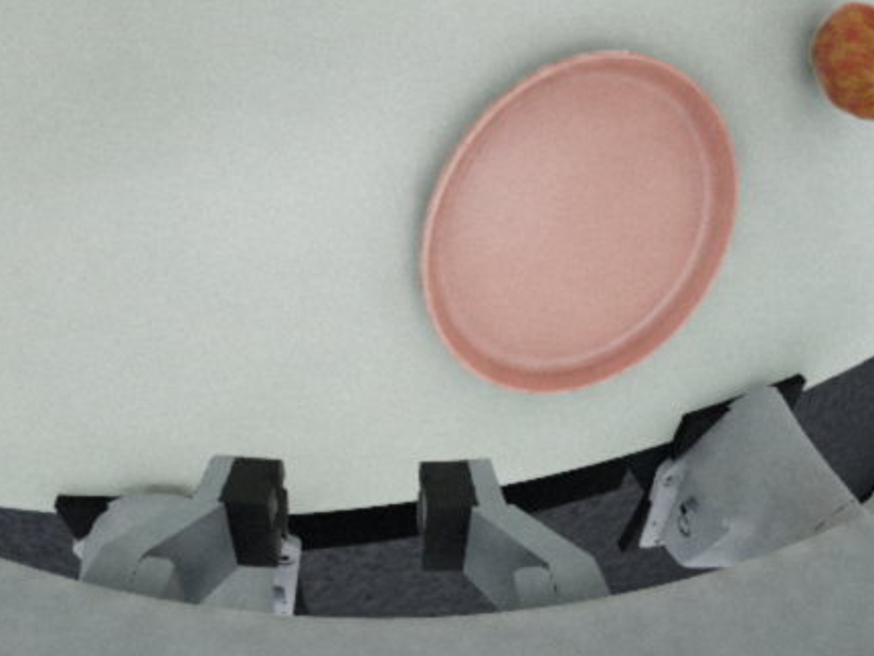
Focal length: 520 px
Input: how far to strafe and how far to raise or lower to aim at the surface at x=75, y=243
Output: 14.6 centimetres to the left / 2.2 centimetres up
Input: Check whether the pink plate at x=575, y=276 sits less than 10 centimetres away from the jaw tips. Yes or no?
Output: no
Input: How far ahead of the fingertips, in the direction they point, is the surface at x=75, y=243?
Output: 13.5 centimetres
